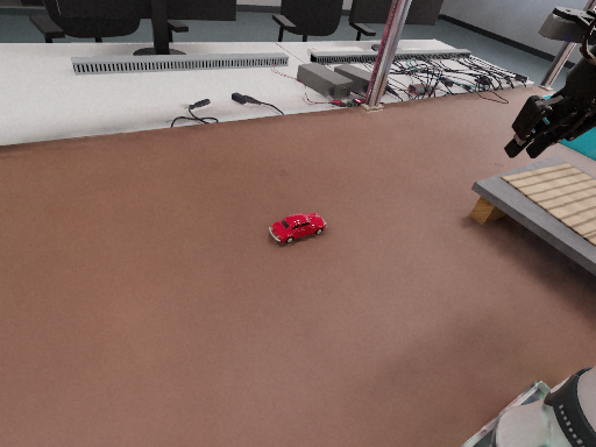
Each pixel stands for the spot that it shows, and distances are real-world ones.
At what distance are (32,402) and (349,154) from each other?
85.9 cm

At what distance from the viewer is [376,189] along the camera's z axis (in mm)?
918

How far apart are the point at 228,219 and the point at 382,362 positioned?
398mm

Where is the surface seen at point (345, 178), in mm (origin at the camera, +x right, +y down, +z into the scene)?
(120, -115, 932)

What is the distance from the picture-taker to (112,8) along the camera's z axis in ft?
3.963

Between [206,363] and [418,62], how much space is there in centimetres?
187.6

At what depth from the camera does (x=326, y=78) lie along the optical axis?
4.302 ft

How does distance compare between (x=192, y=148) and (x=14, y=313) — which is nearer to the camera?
(x=14, y=313)

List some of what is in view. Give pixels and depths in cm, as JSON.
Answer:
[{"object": "board", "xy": [492, 197], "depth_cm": 80.8}, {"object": "red toy car", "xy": [291, 222], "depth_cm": 70.8}]

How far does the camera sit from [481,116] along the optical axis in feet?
4.645

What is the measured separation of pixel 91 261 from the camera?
616 mm

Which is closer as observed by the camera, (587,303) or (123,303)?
(123,303)

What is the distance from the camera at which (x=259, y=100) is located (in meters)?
1.223

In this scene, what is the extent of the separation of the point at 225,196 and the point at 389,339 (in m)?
0.449

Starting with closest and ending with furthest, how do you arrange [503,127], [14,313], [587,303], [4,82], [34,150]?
[14,313]
[587,303]
[34,150]
[4,82]
[503,127]

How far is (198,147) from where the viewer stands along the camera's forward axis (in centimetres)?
93.7

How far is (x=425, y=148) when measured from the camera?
3.721 feet

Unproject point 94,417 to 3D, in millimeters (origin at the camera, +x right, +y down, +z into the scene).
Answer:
(-247, 235, 443)
